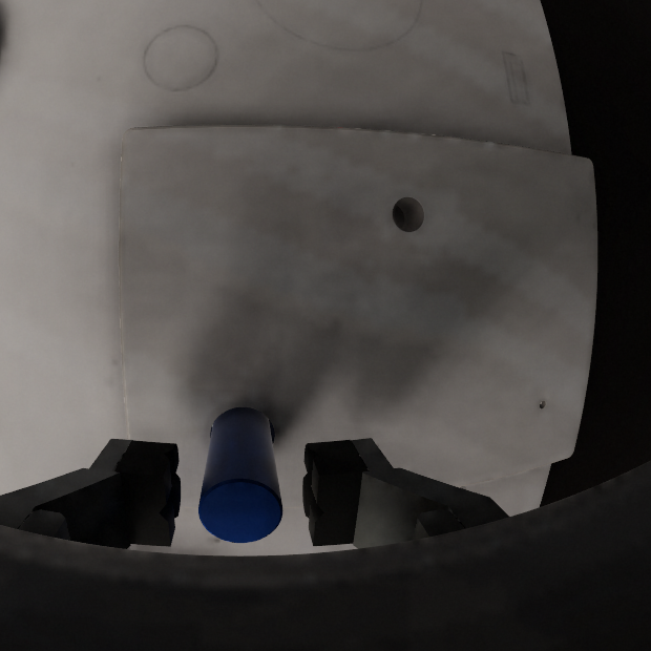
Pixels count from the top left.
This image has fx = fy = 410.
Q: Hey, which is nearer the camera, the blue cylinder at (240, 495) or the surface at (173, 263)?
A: the blue cylinder at (240, 495)
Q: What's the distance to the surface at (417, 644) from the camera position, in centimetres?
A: roughly 2.7 centimetres
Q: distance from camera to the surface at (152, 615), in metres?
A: roughly 0.027 metres
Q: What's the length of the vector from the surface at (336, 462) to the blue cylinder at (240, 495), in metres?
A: roughly 0.019 metres
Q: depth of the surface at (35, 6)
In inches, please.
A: roughly 3.2 inches
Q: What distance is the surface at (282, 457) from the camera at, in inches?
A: roughly 4.3 inches
